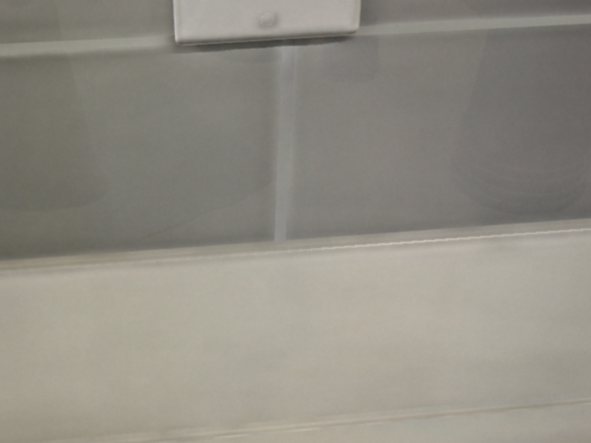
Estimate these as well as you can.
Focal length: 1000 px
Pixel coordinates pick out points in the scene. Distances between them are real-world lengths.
- distance from pixel (220,57) to pixel (384,280): 13.4 centimeters
- pixel (274,130) z distance from camera: 40.5 centimeters
- real distance pixel (16,338) to pixel (344,426): 16.6 centimeters
- pixel (220,57) distance to camera: 38.1 centimeters
- pixel (16,338) z-depth: 44.0 centimeters
- pixel (325,295) depth from viewpoint: 45.4 centimeters
